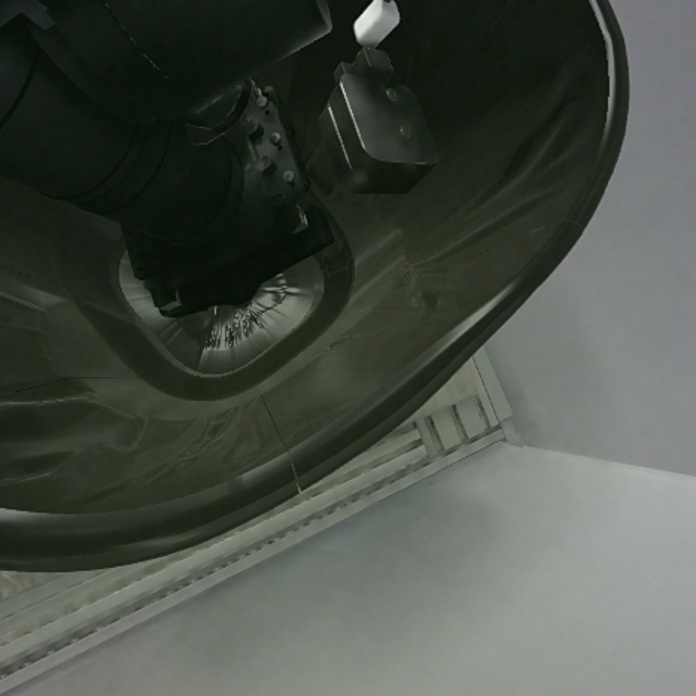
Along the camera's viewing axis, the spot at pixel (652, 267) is 25.9 centimeters out.
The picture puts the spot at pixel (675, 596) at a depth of 20.1 centimeters.
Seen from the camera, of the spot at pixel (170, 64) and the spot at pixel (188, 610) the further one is the spot at pixel (188, 610).
